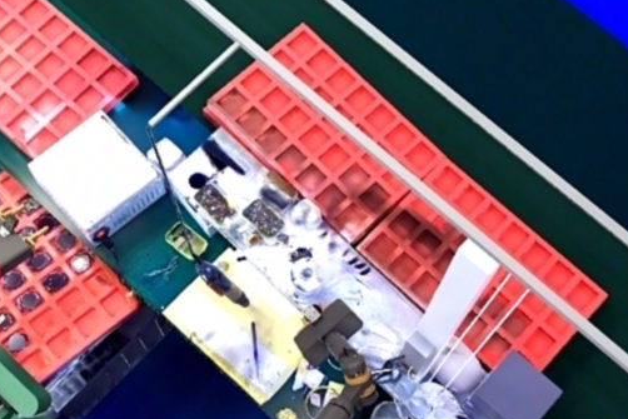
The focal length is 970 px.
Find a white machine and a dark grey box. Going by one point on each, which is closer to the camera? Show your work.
White machine: at (90, 185), depth ≈ 223.5 cm
Dark grey box: at (511, 382), depth ≈ 197.4 cm
Depths: 197.4 < 223.5
Closer to the camera: dark grey box
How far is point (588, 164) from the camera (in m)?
2.446
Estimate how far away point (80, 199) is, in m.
2.224
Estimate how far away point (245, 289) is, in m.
2.312
